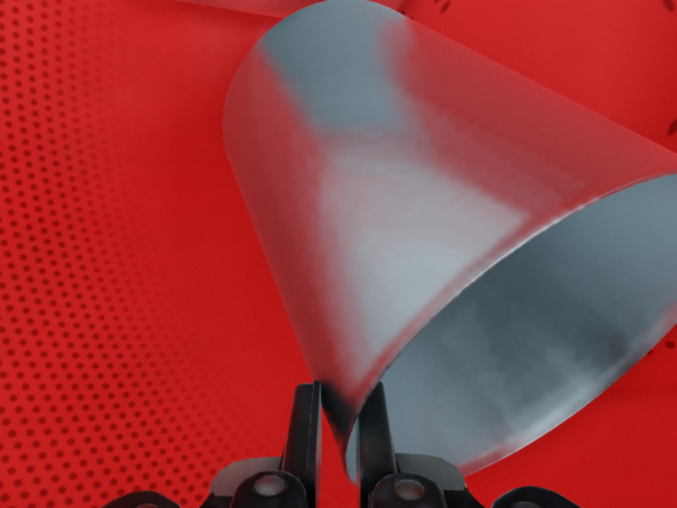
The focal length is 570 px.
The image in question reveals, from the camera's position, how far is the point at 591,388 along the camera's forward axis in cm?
18.2

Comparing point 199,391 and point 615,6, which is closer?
point 615,6

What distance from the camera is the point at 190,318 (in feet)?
0.83

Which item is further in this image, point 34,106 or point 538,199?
point 34,106

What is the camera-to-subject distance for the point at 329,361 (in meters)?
0.12

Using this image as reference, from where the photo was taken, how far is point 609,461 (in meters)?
0.20

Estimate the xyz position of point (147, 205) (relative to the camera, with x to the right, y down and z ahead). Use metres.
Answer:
(-0.086, -0.022, 0.257)

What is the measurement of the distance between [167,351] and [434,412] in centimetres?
11.8

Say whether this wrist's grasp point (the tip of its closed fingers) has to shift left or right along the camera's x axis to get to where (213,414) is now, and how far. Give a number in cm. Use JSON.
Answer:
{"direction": "left", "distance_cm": 5.1}

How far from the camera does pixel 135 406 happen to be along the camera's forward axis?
0.22 m

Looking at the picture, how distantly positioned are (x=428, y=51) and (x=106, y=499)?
0.18 meters

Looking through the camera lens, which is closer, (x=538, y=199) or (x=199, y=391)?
(x=538, y=199)

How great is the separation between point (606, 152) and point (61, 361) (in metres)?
0.20

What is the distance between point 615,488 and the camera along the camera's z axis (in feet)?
0.65

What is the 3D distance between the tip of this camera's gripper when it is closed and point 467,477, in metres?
0.11

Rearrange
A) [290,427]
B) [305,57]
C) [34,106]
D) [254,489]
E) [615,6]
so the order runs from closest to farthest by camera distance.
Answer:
[254,489], [290,427], [305,57], [615,6], [34,106]

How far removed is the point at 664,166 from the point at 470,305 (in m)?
0.11

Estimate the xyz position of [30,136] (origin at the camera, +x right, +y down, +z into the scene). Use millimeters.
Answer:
(-123, -47, 228)

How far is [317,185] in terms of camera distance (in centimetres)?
13.5

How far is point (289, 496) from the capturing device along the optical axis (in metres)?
0.09

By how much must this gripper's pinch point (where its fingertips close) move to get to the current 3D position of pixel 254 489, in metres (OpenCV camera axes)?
(-0.013, -0.002, -0.047)

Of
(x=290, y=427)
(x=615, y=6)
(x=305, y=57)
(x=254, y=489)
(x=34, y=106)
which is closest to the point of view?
(x=254, y=489)

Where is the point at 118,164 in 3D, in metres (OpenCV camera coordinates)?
(-0.097, -0.039, 0.251)

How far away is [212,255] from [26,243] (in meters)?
0.08

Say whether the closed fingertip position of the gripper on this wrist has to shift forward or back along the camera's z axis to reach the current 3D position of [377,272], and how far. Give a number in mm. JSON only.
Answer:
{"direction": "back", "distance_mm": 25}

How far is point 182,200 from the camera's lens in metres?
0.27
